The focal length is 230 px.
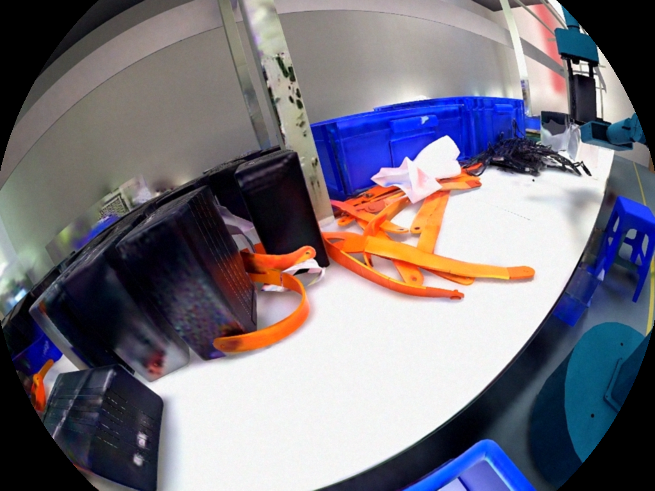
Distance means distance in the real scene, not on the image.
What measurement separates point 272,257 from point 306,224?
5.2 centimetres

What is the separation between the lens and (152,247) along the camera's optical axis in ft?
0.439

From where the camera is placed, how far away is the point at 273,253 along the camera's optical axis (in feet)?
0.840

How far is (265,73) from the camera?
0.841 feet

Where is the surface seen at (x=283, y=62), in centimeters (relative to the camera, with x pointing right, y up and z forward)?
(-6.4, 26.4, 25.6)

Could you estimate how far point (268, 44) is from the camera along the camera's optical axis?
0.772 ft

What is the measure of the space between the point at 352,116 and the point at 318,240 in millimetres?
756

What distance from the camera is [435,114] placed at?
0.417 m

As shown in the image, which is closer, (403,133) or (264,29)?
(264,29)

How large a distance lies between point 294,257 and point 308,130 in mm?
196

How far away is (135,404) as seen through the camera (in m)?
0.115

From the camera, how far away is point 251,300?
24.0cm

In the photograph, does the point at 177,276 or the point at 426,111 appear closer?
the point at 177,276

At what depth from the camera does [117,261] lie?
0.471 feet

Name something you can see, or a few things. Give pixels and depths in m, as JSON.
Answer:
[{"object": "crumpled white sheet", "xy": [414, 185], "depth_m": 0.333}, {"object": "black power box", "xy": [277, 211], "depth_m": 0.237}, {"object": "long orange strap", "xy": [368, 244], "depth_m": 0.257}]

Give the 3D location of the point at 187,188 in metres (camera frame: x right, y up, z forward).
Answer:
(-0.195, 0.079, 0.276)

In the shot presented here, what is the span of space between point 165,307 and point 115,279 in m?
0.053
